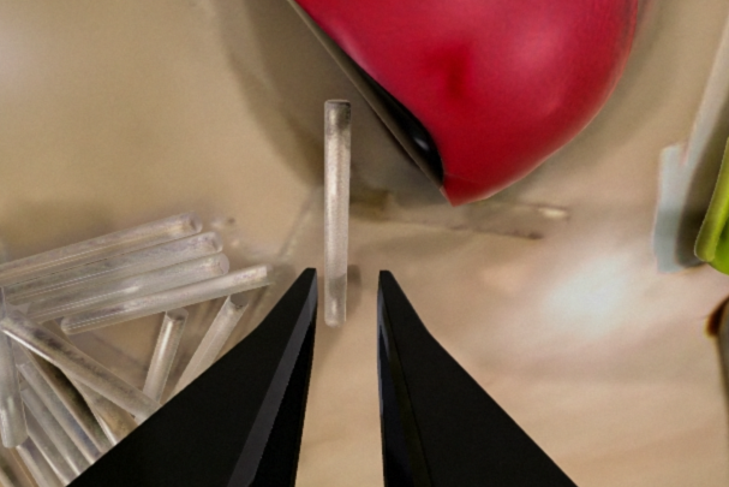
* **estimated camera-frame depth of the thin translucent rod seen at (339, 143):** 0.098 metres
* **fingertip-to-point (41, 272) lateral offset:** Left by 0.094 metres
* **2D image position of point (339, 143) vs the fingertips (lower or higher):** Higher
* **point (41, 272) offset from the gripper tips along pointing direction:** 0.005 metres
